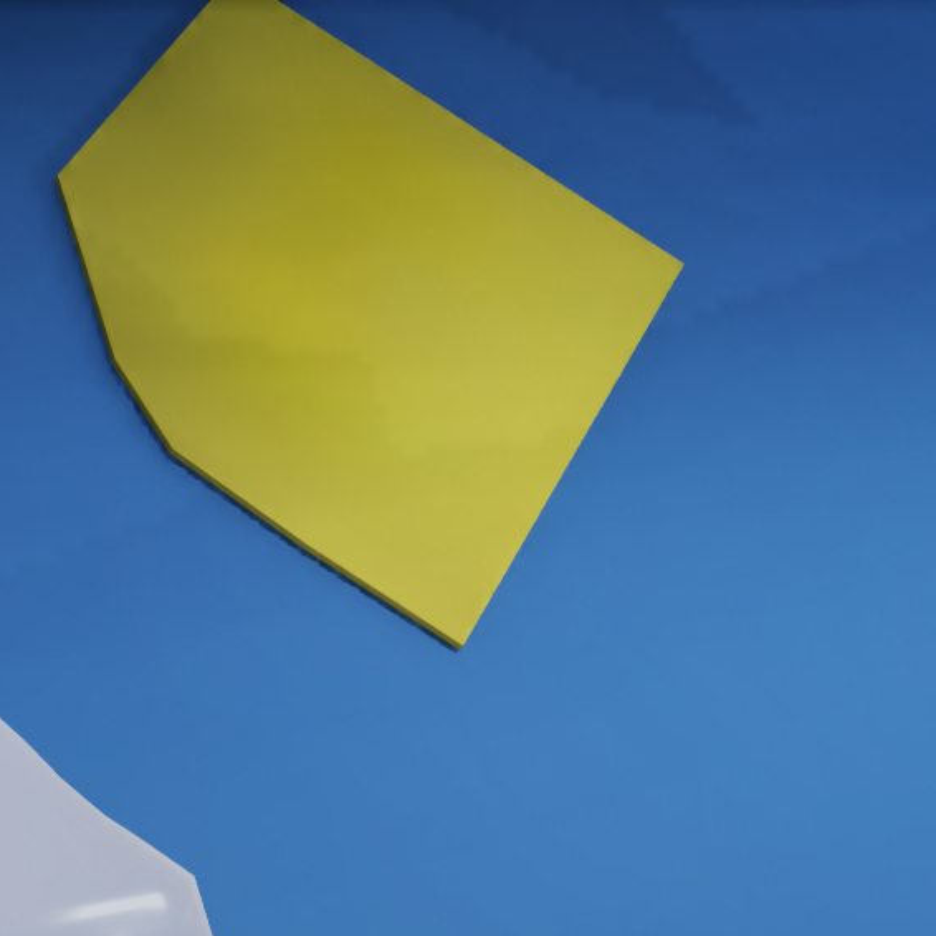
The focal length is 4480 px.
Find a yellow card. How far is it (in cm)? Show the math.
Position in the image: (268, 298)
Opposite edges: (86, 142), (572, 457)
Size in pixels = √((572 - 86)² + (457 - 142)²) = 579 px
True size ≈ 7.0 cm
Depth = focal length · true size / size in pixels = 4480 · 7.0 / 579 = 54.2 cm
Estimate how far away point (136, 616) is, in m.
0.48
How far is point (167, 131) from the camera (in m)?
0.55
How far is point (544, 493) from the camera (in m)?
0.54
